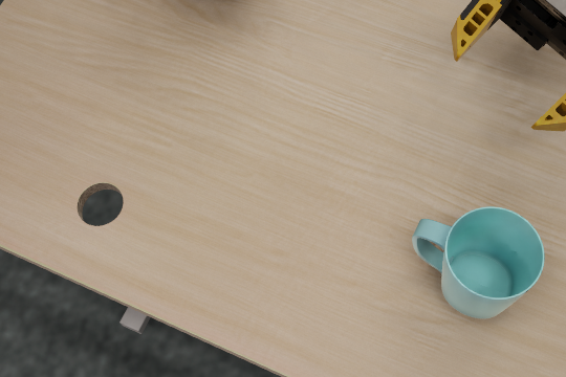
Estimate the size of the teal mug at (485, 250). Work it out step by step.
Actual span ~ 9.7 cm
Endpoints: (441, 278), (529, 223)
Span in pixels = sqrt((529 - 441)**2 + (278 - 223)**2) = 104 px
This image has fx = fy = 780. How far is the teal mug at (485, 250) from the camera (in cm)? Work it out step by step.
Depth = focal length * actual span / span in pixels = 780 * 9.7 / 104 = 72.7 cm
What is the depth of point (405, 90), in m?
0.889
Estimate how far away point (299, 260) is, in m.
0.814
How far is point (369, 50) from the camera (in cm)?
91.3
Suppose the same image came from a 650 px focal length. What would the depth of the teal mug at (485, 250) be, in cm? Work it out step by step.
Depth = focal length * actual span / span in pixels = 650 * 9.7 / 104 = 60.6 cm
